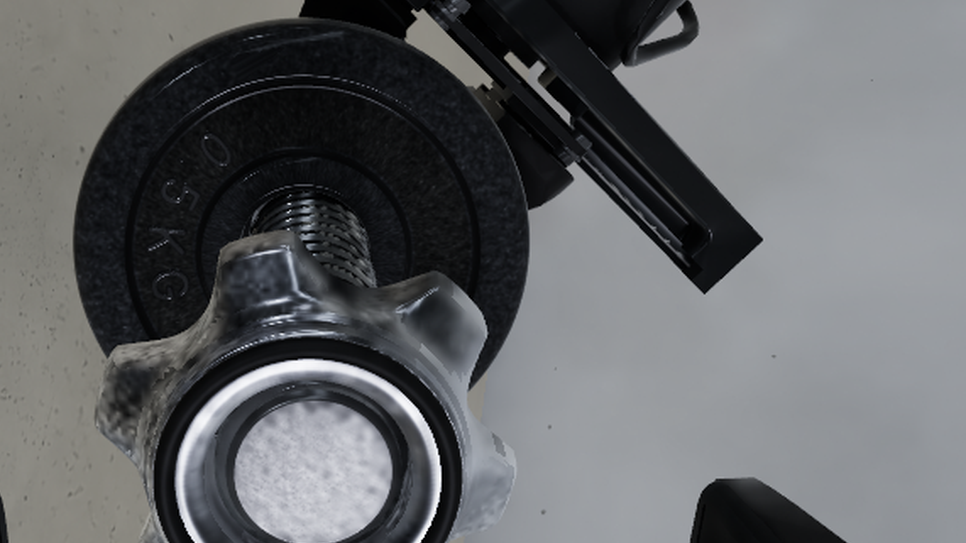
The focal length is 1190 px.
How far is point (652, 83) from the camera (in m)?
0.82
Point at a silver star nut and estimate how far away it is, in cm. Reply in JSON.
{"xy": [351, 340], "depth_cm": 13.9}
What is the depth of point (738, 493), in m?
0.11
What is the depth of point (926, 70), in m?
0.72
